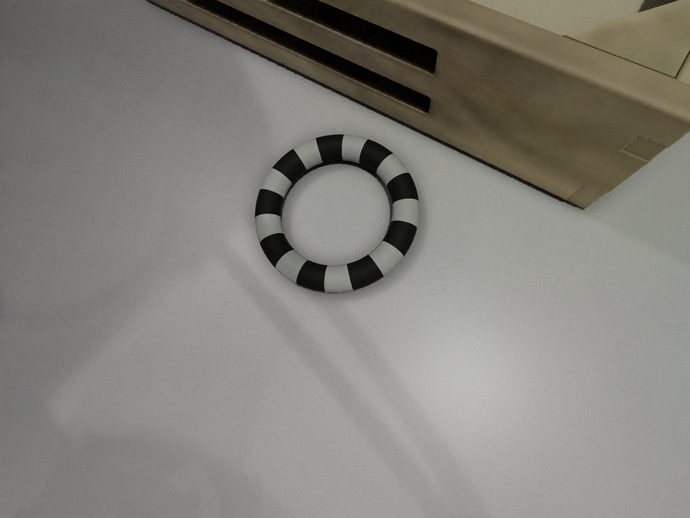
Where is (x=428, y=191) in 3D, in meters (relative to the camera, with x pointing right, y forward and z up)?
(0.031, 0.145, 0.025)

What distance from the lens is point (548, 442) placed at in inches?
4.77

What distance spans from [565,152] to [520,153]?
0.01 m

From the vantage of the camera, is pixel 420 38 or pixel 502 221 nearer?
pixel 420 38

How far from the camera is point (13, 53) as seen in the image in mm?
188

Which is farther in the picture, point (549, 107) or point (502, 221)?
point (502, 221)

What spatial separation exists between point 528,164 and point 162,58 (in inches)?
6.40

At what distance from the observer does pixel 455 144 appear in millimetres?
144

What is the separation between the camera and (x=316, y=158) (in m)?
0.15

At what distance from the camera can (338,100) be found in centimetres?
15.9

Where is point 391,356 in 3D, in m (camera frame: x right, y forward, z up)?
(0.016, 0.133, -0.033)

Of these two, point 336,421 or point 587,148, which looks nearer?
point 587,148

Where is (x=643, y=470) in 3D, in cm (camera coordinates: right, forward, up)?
(9.0, 11.6, -6.4)

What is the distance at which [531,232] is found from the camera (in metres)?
0.14

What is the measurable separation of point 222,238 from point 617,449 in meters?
0.15

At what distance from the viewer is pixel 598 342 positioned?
0.414ft

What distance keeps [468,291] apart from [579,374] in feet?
0.14

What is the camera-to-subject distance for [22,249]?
6.35 inches

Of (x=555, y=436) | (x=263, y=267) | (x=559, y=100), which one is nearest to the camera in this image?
(x=559, y=100)

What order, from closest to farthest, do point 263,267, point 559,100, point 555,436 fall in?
point 559,100
point 555,436
point 263,267

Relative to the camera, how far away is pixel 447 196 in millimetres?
144

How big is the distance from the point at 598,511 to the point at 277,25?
0.19 m

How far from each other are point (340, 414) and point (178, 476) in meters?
0.06
